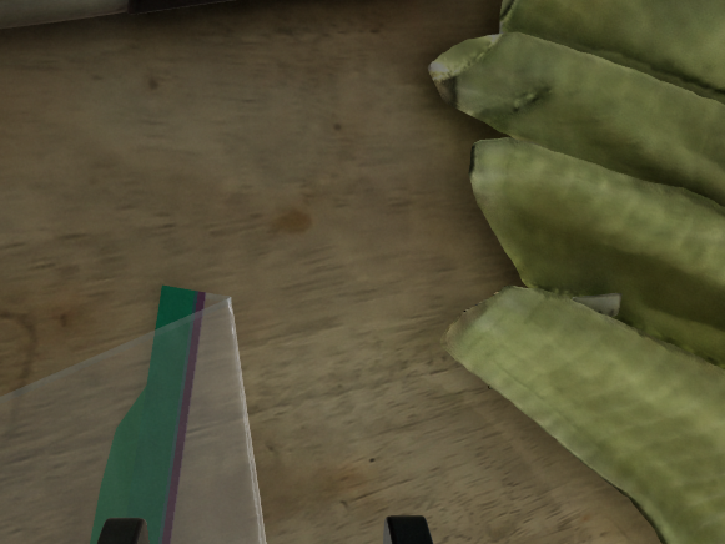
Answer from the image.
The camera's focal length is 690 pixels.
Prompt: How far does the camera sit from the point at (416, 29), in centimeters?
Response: About 27.2cm

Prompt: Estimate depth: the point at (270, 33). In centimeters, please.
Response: About 24.7cm

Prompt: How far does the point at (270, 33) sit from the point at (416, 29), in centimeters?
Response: About 5.9cm

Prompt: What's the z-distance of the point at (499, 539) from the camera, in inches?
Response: About 9.7in

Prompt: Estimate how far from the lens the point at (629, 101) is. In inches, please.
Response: About 9.9in

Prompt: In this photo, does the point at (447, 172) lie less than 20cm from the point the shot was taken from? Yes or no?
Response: No

